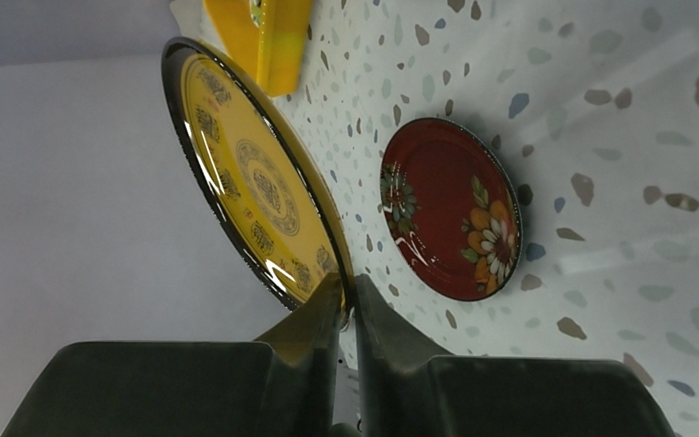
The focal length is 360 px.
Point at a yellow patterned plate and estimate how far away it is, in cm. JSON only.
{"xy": [209, 119], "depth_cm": 19.5}
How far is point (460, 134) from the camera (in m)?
0.260
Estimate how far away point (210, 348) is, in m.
0.035
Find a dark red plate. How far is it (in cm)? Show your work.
Position in the image: (452, 218)
Endpoints: (415, 119), (486, 298)
Size in pixels = sqrt((486 - 415)^2 + (298 - 119)^2) = 193 px
Real size: about 15.5 cm
Depth = focal length * real size / size in pixels = 360 * 15.5 / 193 = 28.9 cm
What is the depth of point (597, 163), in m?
0.204
